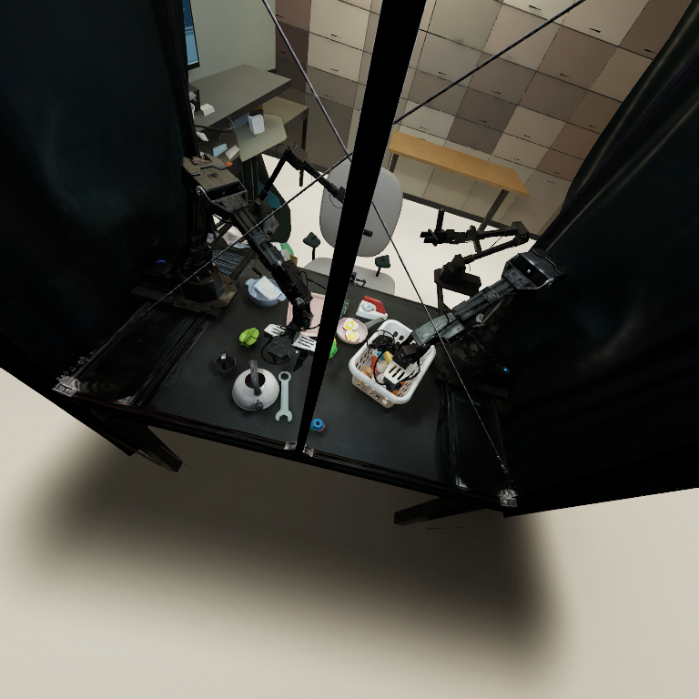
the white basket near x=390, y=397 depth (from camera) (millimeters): 727
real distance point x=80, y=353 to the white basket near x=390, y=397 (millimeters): 837
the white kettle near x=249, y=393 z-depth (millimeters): 695
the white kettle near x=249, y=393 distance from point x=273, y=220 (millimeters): 915
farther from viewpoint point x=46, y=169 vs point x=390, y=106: point x=46, y=169
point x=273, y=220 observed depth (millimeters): 1249
